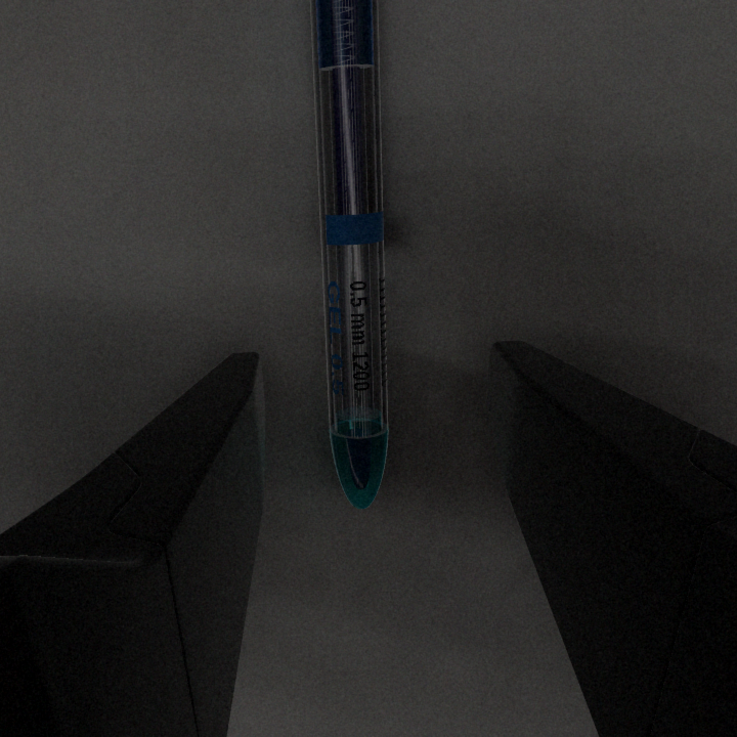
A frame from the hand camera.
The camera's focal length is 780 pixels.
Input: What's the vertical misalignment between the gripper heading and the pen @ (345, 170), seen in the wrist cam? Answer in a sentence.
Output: Move 2.5 centimetres up.
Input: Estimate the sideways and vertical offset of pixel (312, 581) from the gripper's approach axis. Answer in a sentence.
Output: To center pixel (312, 581) on the tool axis, the gripper moves 0.8 centimetres to the left and 5.2 centimetres down.
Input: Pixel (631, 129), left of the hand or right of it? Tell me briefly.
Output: Confirmed: right.
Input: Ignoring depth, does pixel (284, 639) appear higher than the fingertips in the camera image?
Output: No.
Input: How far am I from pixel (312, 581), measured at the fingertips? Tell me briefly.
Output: 5.4 centimetres.
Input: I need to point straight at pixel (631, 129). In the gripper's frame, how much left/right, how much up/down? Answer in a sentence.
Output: The alignment correction needed for pixel (631, 129) in the end effector's frame is 4.2 centimetres to the right and 2.9 centimetres up.
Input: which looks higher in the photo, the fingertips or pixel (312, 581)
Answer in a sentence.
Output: In the photo, the fingertips appear higher than pixel (312, 581).
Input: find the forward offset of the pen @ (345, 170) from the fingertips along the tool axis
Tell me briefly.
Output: 2.1 centimetres.
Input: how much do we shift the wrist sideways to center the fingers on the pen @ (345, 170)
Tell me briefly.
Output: Roughly 0.4 centimetres to the left for the pen @ (345, 170).
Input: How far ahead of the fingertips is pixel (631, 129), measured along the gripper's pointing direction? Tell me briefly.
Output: Approx. 3.2 centimetres.
